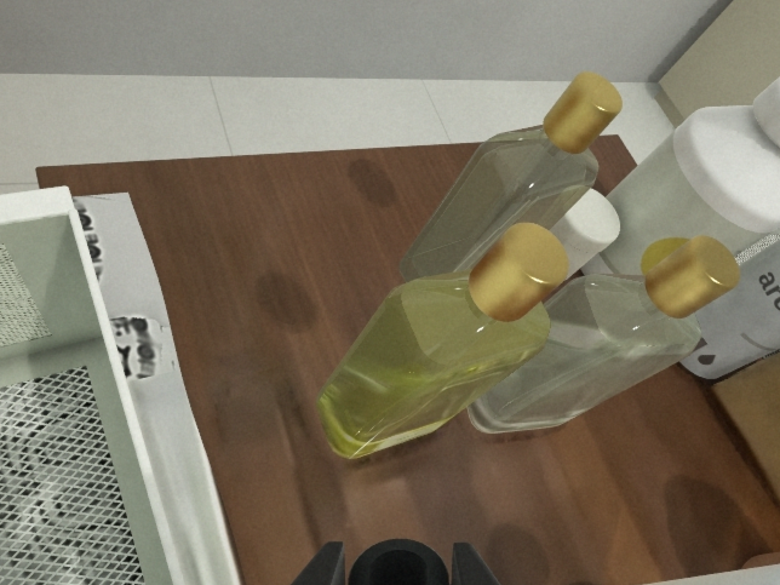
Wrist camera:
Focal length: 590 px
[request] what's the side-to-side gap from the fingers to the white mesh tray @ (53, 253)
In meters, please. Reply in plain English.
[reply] Compared with the fingertips, the white mesh tray @ (53, 253) sits off to the side by 0.127 m to the left.
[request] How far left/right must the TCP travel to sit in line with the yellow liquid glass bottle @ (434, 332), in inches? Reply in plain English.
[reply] The left-right offset of the yellow liquid glass bottle @ (434, 332) with respect to the end effector is 0.4 in to the right.
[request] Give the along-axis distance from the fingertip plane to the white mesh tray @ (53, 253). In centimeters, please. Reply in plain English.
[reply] Ignoring sideways offset, the white mesh tray @ (53, 253) is ahead of the fingertips along the gripper's axis by 12.8 cm.
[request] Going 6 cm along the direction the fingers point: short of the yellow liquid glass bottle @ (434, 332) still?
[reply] yes
